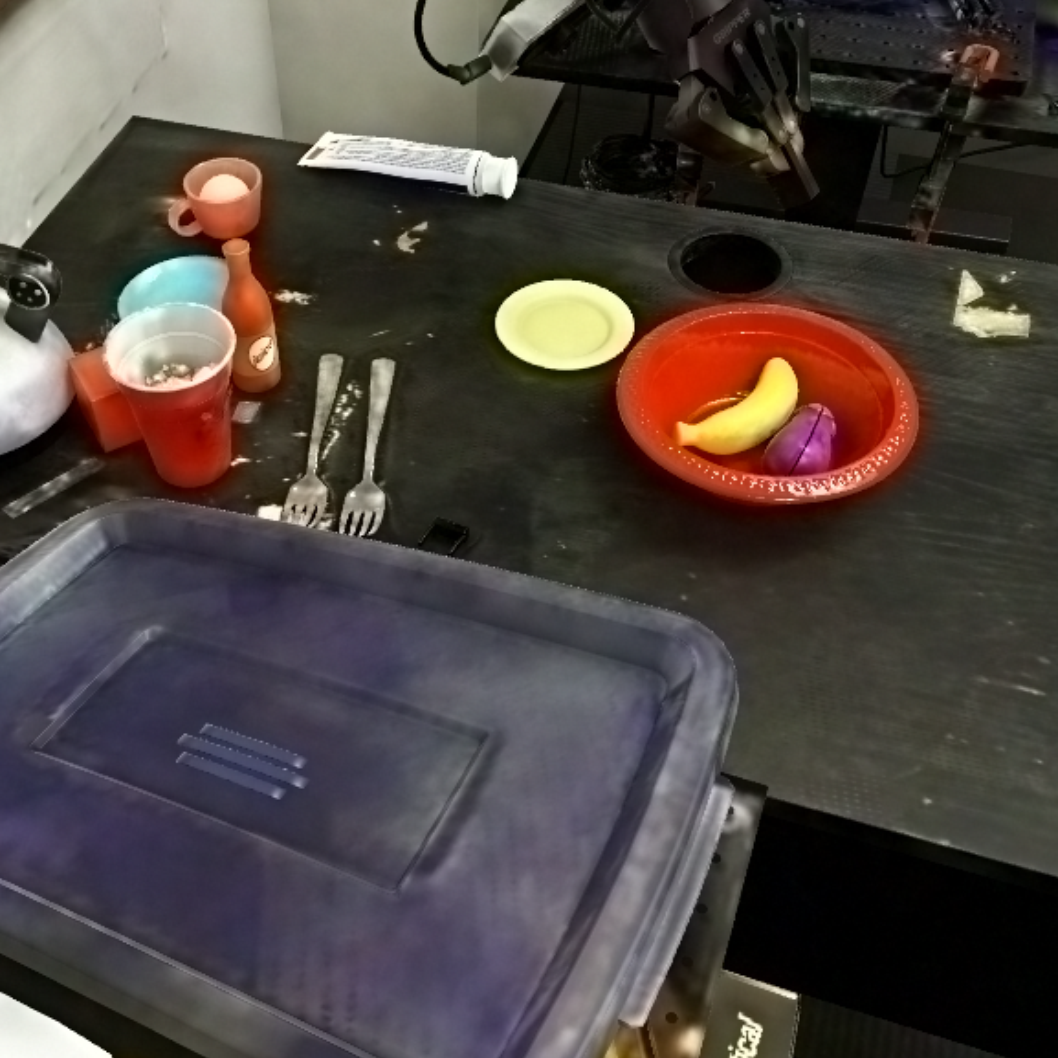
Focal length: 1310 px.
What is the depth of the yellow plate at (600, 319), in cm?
91.1
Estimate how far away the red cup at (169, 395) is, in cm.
82.1
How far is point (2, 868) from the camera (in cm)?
51.9
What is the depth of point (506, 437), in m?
0.855
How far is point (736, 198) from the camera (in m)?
2.108
